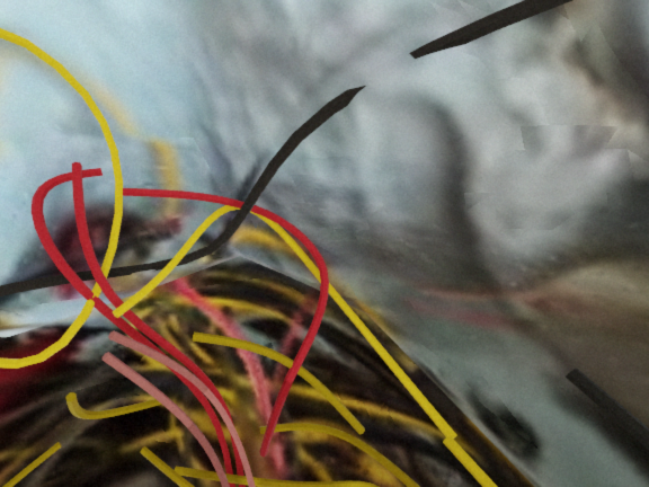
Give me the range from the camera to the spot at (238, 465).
10.6 centimetres

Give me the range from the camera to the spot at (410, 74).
6.0 centimetres

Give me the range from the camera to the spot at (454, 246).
8.8 centimetres

